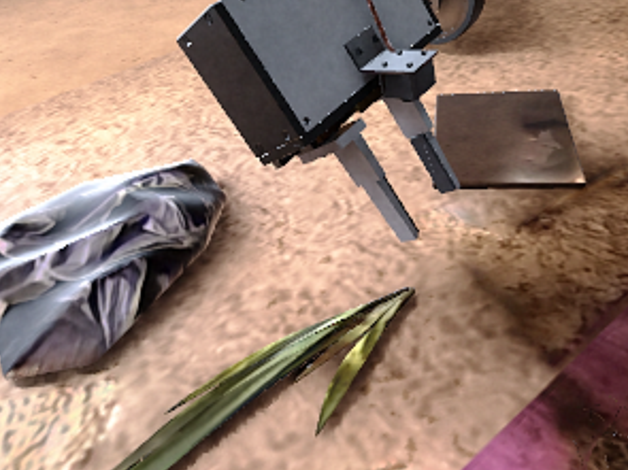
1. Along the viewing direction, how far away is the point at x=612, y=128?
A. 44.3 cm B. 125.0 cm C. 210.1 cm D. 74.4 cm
D. 74.4 cm
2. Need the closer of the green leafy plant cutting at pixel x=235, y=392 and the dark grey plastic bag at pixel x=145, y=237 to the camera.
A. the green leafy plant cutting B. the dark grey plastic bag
A. the green leafy plant cutting
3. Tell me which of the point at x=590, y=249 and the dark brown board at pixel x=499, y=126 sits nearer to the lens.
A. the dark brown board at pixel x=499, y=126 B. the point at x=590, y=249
B. the point at x=590, y=249
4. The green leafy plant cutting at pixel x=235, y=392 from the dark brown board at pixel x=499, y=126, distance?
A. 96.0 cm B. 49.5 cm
B. 49.5 cm
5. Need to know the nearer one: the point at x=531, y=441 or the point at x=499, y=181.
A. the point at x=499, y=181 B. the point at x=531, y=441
B. the point at x=531, y=441
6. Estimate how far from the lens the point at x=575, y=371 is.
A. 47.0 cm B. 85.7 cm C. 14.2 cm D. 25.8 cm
A. 47.0 cm
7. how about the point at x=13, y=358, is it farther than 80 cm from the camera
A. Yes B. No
B. No
